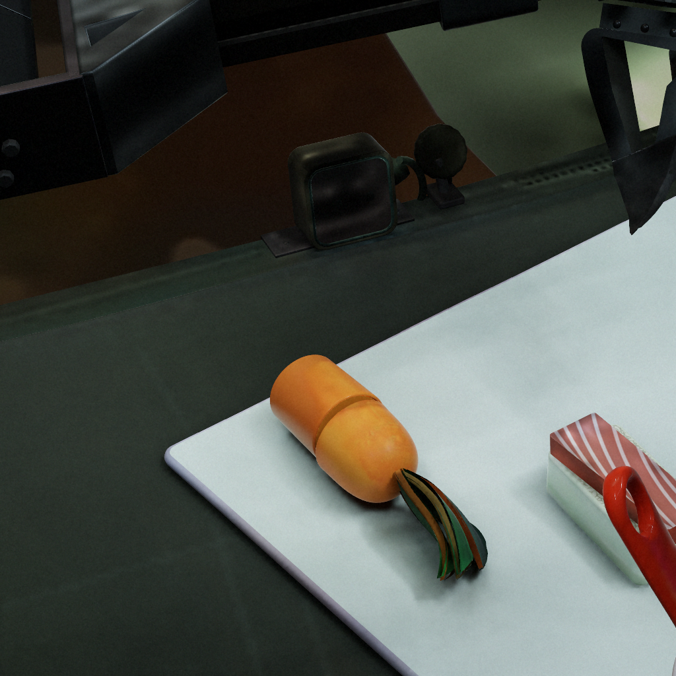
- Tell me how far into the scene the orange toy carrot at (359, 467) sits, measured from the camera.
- 89.3 cm from the camera.
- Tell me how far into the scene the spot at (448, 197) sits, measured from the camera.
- 111.2 cm from the camera.
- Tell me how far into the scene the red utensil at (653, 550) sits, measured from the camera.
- 65.8 cm from the camera.
